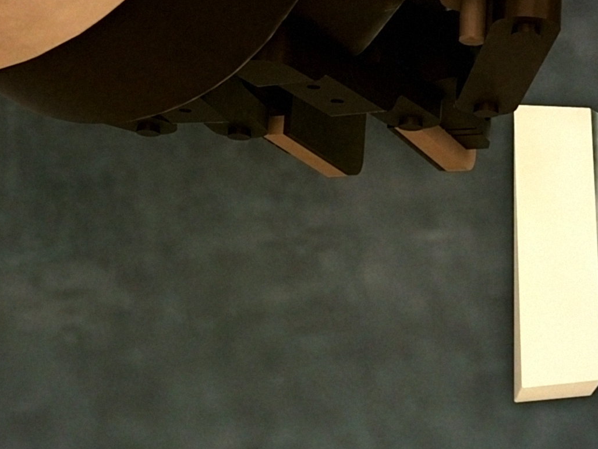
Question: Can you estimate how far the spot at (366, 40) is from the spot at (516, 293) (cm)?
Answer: 17.3 cm

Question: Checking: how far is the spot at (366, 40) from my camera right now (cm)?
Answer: 39.3 cm

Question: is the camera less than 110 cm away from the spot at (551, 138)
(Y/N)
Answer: Y

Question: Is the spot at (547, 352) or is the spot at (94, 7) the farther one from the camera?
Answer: The spot at (547, 352)

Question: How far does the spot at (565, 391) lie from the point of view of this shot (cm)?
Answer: 54.5 cm

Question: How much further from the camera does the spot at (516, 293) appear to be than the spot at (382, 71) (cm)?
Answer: 14.2 cm

